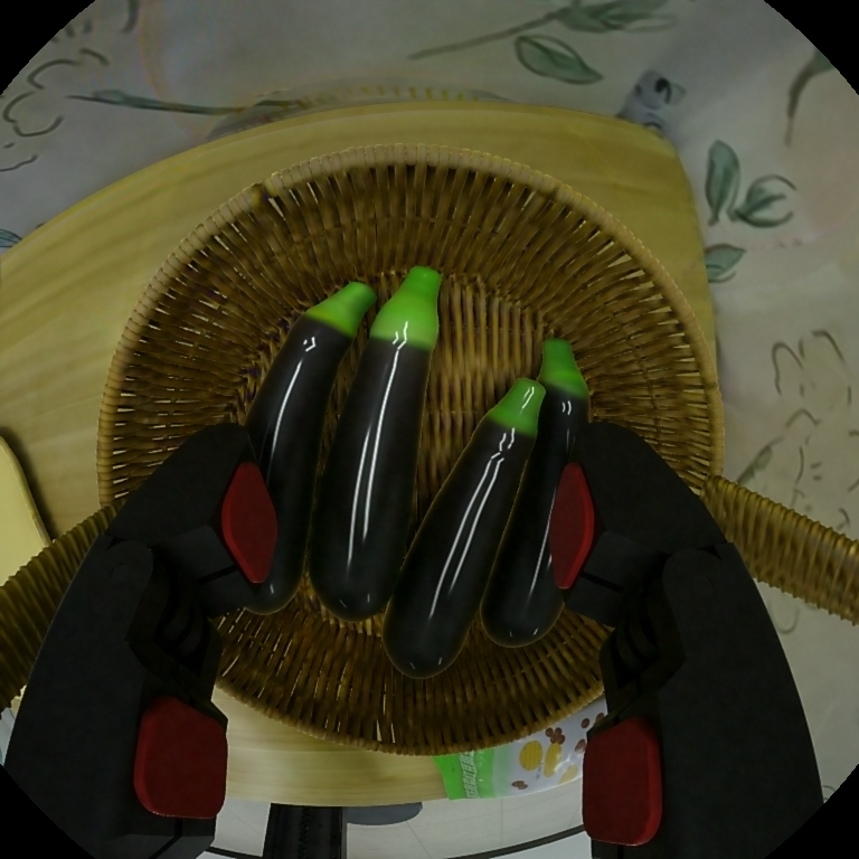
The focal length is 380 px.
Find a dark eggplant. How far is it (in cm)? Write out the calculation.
Position in the image: (366, 504)
Edge pixels: (333, 433), (419, 451)
Span in the image = √((419 - 333)² + (451 - 433)²) = 88 px
Physical span ≈ 3.6 cm
Distance from the camera = focal length × physical span / span in the image = 380 × 3.6 / 88 = 15.5 cm
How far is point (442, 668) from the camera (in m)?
0.16
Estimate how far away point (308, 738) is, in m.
0.23
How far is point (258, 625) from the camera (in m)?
0.17
